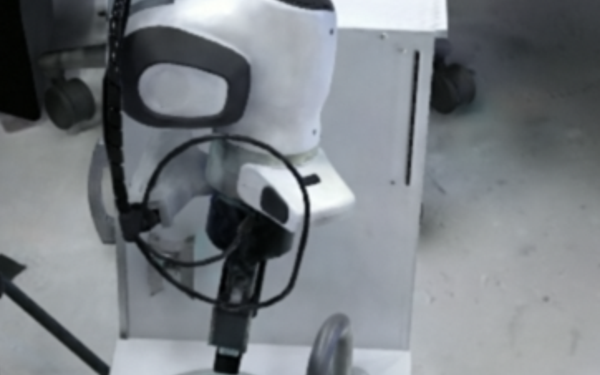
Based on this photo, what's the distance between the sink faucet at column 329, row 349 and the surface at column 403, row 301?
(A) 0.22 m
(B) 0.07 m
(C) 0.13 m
A
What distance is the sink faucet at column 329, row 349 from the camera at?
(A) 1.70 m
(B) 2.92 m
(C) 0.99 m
A
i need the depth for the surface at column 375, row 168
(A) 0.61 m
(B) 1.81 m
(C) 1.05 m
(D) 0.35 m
B
